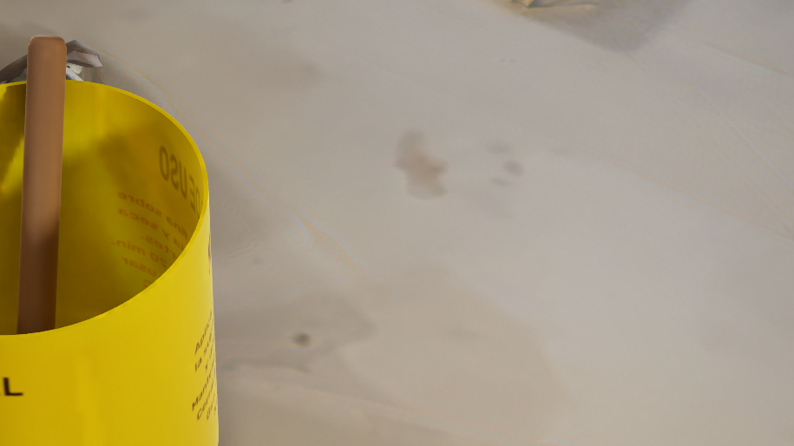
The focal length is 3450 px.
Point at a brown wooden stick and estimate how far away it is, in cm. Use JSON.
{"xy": [43, 52], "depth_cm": 97.9}
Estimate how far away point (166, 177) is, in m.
1.00
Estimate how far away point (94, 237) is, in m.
1.04
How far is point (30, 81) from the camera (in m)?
0.98
